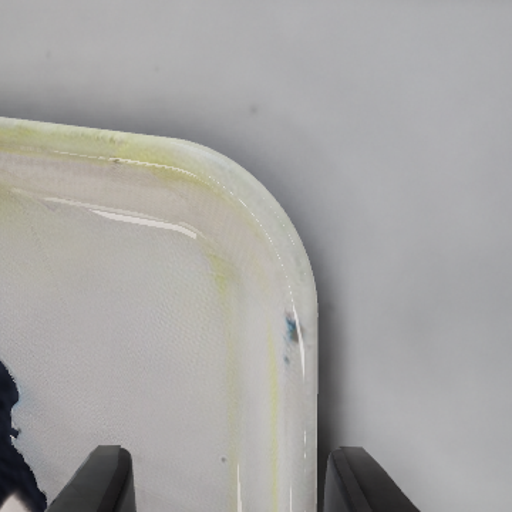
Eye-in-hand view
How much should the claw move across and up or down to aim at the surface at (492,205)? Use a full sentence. The gripper is lined up with the surface at (492,205) once it moves 3.8 cm to the right and 4.5 cm up.
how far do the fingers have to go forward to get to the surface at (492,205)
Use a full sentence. The forward distance from the fingertips along the approach axis to the surface at (492,205) is 0.9 cm.
